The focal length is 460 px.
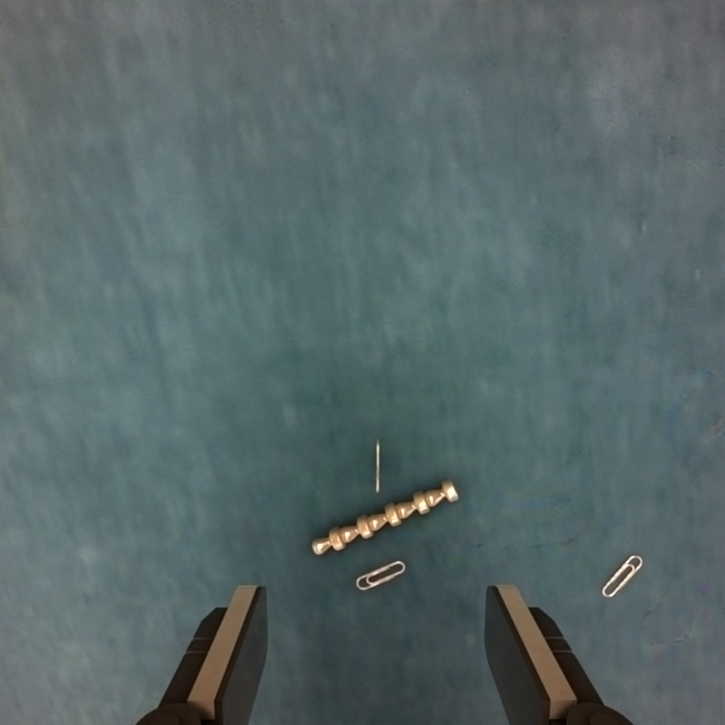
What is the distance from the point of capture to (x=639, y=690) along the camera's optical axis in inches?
10.18

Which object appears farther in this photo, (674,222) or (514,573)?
(514,573)

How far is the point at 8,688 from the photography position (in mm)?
263

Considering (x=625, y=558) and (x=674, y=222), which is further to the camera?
(x=625, y=558)

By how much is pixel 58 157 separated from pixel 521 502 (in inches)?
11.33

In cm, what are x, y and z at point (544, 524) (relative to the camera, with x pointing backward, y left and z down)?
(-24.4, -9.7, 8.7)

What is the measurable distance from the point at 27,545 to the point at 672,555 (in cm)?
34.9

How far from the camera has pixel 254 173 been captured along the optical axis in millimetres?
218

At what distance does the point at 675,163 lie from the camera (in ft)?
0.707

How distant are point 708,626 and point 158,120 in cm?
38.9

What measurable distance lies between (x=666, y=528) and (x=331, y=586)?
0.600ft

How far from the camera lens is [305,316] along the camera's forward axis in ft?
0.749

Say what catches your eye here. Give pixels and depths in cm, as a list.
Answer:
- beaded rod (431, 498): 23.2 cm

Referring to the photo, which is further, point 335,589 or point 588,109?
point 335,589

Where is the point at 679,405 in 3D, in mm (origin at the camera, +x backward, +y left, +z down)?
(-233, -162, 22)

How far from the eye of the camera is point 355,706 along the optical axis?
0.860 feet

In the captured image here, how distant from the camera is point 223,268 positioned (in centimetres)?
22.5

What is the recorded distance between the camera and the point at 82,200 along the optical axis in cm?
22.1
